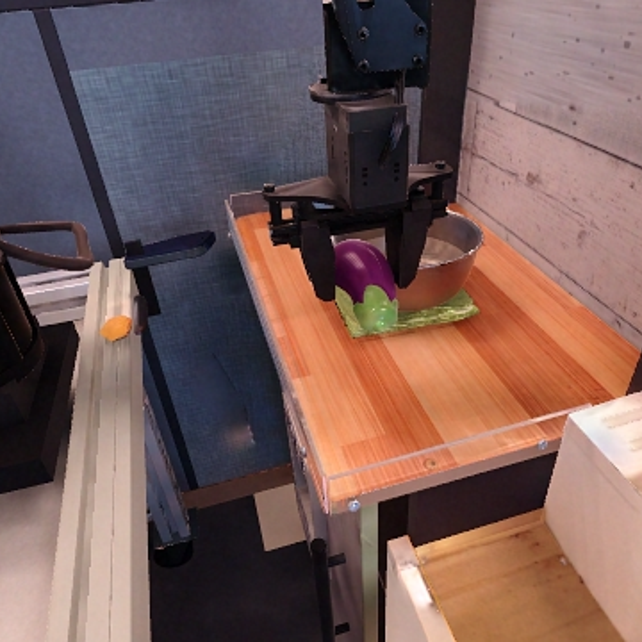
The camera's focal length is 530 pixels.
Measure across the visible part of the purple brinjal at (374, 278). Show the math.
Real size ≈ 2.9 cm
Endpoints: (349, 294), (391, 269)
Size in pixels = √((391 - 349)² + (294 - 269)²) = 49 px
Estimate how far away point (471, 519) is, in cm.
35.3
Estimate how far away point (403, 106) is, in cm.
22.8
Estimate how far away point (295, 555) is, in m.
0.82
